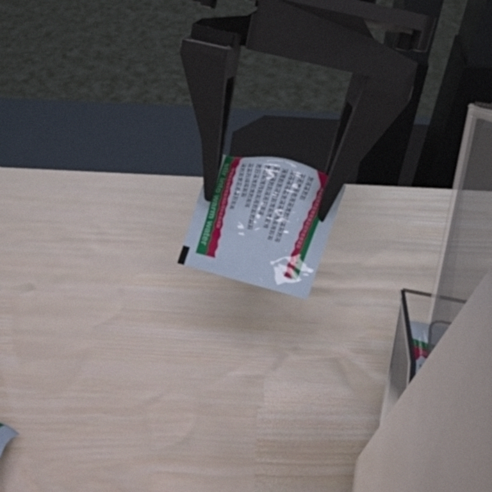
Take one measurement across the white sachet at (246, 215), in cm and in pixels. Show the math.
True size ≈ 6.8 cm
Edges: (197, 200), (326, 241)
Apparent size = √((326 − 197)² + (241 − 200)²) = 135 px
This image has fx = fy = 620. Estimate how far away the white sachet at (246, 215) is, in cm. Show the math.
Depth = focal length × true size ÷ apparent size = 620 × 6.8 ÷ 135 = 31.2 cm
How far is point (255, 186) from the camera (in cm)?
30.1
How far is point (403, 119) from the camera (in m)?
0.86
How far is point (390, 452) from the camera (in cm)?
21.8
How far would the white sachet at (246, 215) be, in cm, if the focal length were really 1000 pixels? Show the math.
Depth = focal length × true size ÷ apparent size = 1000 × 6.8 ÷ 135 = 50.4 cm
